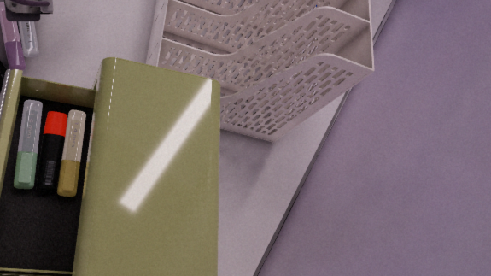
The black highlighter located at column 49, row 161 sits 60.1cm from the camera.
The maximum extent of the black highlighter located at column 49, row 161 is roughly 7.5cm.
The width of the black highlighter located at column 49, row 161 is 2.6cm.
